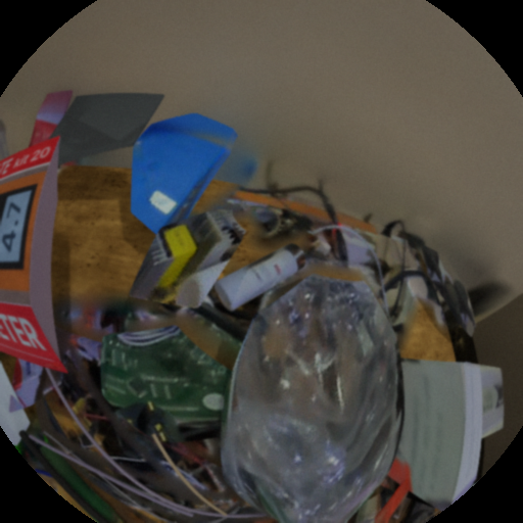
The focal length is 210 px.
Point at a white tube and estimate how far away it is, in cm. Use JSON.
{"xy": [279, 266], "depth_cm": 18.3}
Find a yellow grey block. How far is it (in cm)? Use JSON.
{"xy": [200, 246], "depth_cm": 14.5}
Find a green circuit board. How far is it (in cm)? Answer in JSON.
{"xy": [157, 387], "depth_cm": 10.5}
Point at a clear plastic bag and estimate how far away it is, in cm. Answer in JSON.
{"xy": [282, 392], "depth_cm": 10.3}
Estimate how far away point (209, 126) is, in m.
0.17
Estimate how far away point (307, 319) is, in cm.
14.3
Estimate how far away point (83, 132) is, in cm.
13.9
